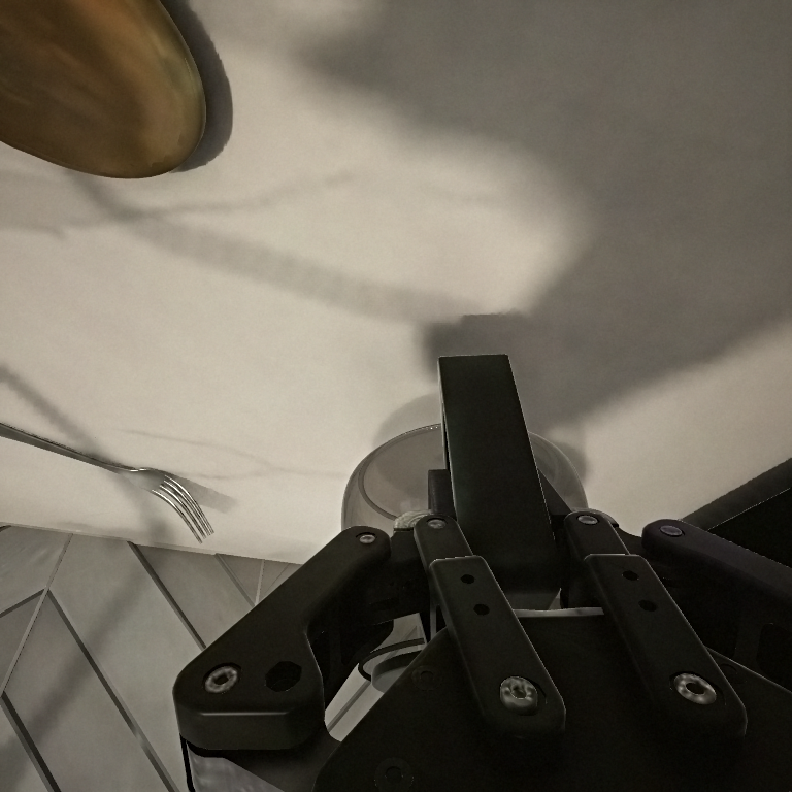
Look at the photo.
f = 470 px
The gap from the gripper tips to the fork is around 0.241 m.
